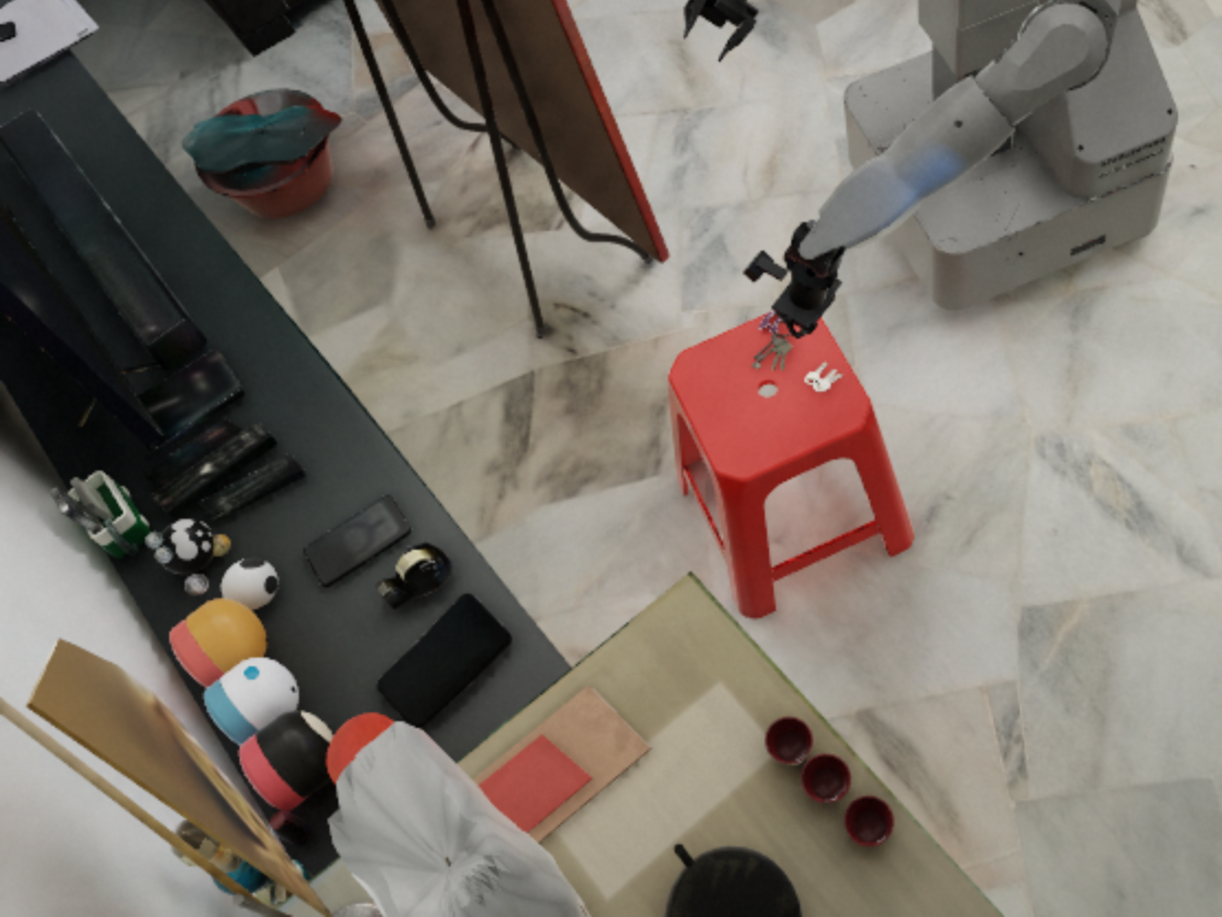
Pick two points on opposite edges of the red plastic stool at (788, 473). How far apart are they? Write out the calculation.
Actual size: about 45.0 cm
Edge pixels: (723, 332), (827, 556)
Size in the image = sqrt((827 - 723)^2 + (556 - 332)^2) = 247 px
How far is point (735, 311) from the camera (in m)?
2.824
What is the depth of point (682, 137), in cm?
309.6
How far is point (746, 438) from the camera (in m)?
2.152
